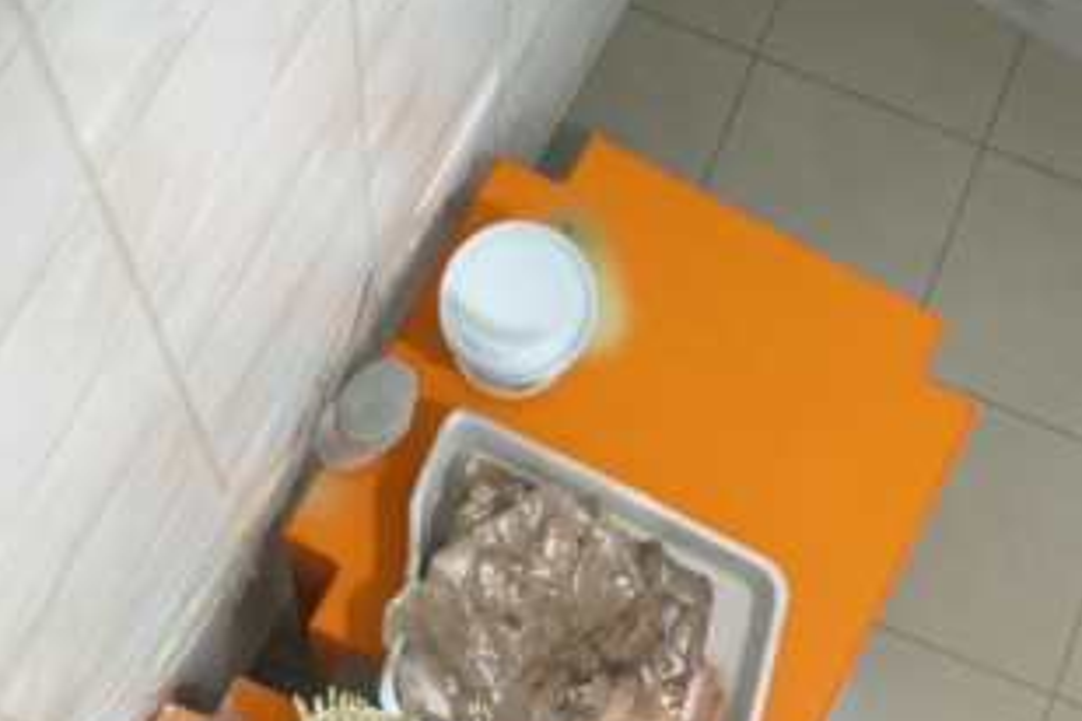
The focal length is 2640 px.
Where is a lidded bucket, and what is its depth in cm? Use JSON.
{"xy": [526, 337], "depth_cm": 306.0}
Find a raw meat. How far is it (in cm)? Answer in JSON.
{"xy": [586, 621], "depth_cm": 308.0}
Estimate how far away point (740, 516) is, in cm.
318.9
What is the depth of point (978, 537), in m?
3.946
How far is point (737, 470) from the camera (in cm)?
320.3
